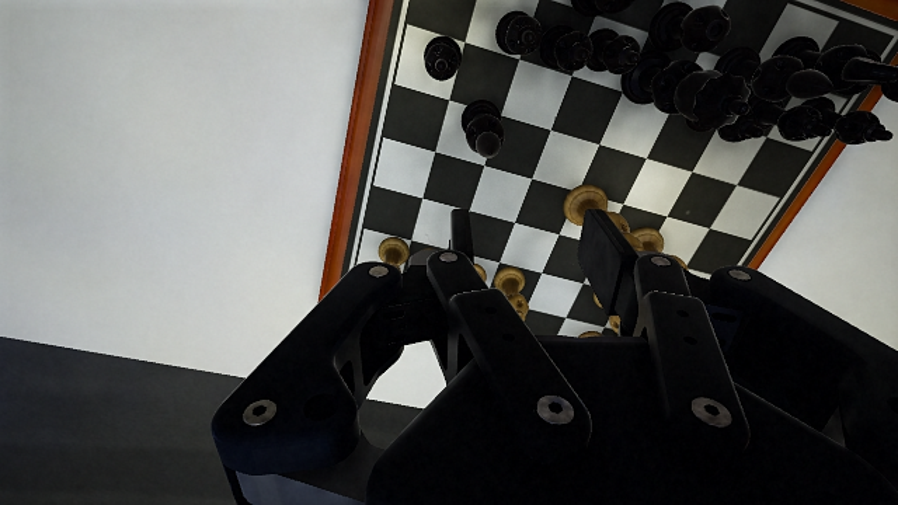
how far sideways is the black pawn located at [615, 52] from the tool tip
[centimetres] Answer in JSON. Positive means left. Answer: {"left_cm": -7.1}
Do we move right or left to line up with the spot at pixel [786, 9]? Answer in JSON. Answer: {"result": "right"}
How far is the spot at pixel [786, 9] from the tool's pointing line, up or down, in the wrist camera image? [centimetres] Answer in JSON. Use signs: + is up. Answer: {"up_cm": 7.2}
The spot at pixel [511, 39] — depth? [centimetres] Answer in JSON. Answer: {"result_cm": 26.1}
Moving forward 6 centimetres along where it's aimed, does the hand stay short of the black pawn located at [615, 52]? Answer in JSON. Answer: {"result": true}
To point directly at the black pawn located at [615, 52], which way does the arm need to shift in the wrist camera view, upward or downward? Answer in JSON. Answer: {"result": "up"}
